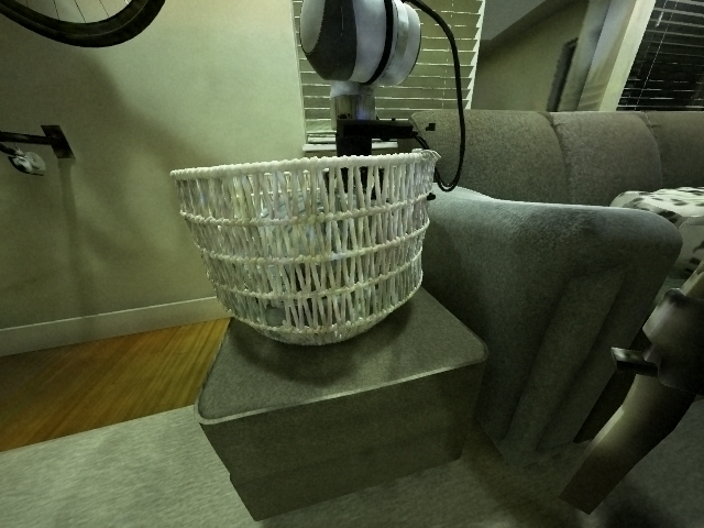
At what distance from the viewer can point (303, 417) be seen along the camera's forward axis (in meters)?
0.338

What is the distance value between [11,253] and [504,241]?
175.5 cm

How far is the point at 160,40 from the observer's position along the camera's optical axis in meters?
0.783

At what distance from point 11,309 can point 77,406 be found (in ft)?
2.099

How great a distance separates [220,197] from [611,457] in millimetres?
432

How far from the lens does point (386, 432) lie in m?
0.398

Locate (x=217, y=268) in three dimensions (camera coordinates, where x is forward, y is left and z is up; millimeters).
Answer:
(359, 218, -8)

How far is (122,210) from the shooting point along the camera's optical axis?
94.5 cm

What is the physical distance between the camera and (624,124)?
1.075 meters

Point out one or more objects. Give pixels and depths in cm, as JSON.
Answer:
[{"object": "ottoman", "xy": [383, 396], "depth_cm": 35.7}, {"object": "white woven basket", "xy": [205, 228], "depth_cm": 32.4}]

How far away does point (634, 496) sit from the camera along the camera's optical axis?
518mm

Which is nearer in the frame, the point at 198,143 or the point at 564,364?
the point at 564,364

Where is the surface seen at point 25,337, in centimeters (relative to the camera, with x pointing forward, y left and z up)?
(103.0, 151.4, -34.0)

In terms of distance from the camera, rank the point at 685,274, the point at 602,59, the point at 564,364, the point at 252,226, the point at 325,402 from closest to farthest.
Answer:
the point at 252,226, the point at 325,402, the point at 564,364, the point at 685,274, the point at 602,59

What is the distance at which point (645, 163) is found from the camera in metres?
1.054

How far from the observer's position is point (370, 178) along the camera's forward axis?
11.36 inches

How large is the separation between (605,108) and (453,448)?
2.015 m

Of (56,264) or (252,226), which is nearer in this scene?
(252,226)
